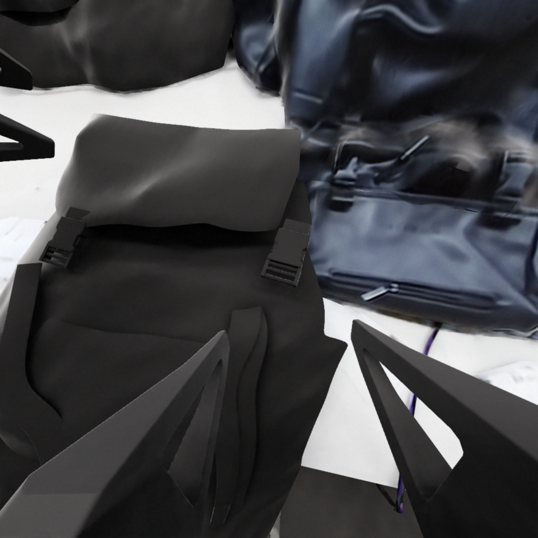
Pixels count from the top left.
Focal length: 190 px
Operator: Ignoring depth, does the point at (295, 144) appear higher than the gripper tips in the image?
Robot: yes
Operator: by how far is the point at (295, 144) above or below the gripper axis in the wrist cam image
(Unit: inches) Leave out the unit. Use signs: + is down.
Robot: -4.5
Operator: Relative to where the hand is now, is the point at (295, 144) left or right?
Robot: right
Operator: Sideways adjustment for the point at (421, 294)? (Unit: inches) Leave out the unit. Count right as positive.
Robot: 6.5
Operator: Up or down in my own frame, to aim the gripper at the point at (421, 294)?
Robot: down
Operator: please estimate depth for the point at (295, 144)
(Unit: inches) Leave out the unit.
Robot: 8.6
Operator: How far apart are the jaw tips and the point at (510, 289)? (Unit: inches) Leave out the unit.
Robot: 10.2
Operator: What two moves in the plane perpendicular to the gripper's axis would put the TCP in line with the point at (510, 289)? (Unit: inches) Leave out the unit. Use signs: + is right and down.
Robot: (9.5, 1.0)
